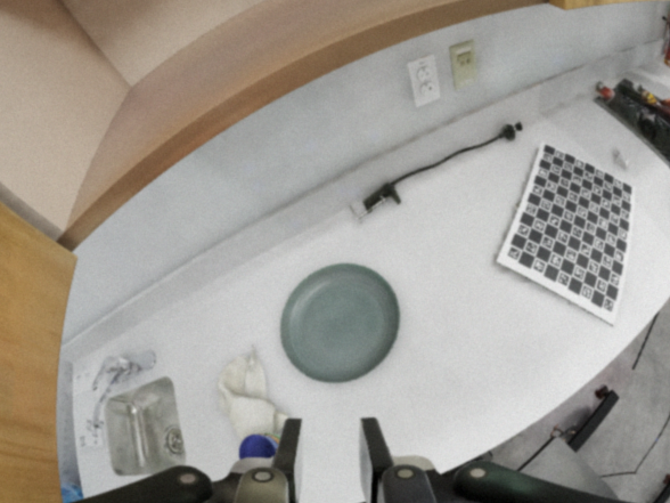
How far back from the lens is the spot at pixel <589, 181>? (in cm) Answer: 53.6
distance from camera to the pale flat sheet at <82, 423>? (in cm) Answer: 68.8
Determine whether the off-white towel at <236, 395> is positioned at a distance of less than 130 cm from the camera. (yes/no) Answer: Yes
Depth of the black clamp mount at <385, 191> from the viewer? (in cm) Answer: 70.9
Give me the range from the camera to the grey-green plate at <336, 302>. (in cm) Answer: 63.0
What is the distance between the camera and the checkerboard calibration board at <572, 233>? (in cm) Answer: 50.5
